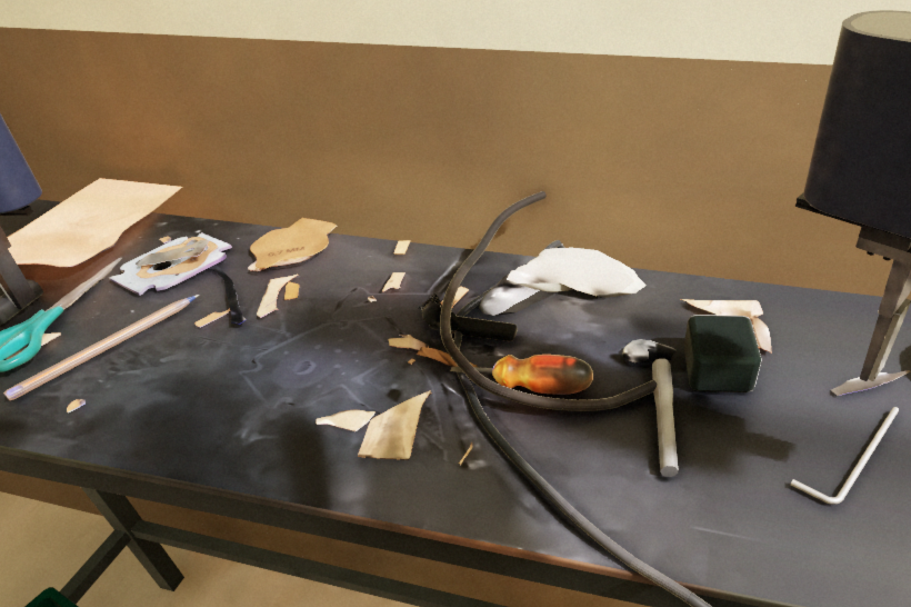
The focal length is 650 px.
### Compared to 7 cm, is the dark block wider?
No

